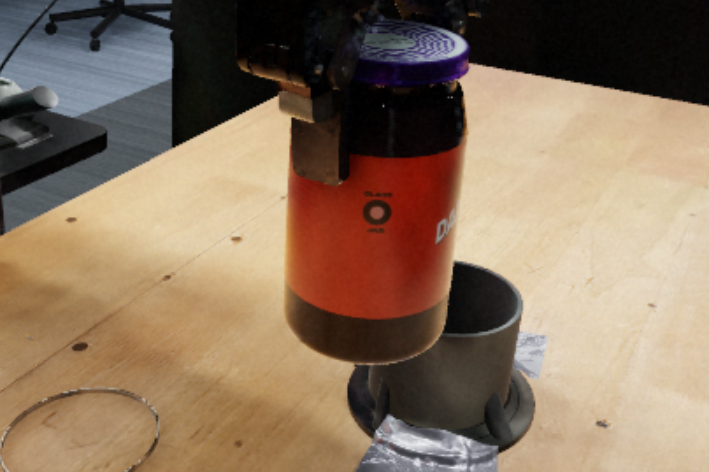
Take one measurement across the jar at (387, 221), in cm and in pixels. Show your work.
Real size ≈ 7.0 cm
Edges: (286, 217), (457, 225)
Apparent size = √((457 − 286)² + (225 − 217)²) = 171 px
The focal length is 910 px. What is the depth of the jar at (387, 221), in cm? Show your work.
Depth = focal length × real size ÷ apparent size = 910 × 7.0 ÷ 171 = 37.3 cm
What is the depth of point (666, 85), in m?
1.08
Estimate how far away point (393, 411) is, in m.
0.48
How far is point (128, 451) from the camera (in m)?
0.47
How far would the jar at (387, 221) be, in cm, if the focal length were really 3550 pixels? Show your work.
Depth = focal length × real size ÷ apparent size = 3550 × 7.0 ÷ 171 = 145.3 cm
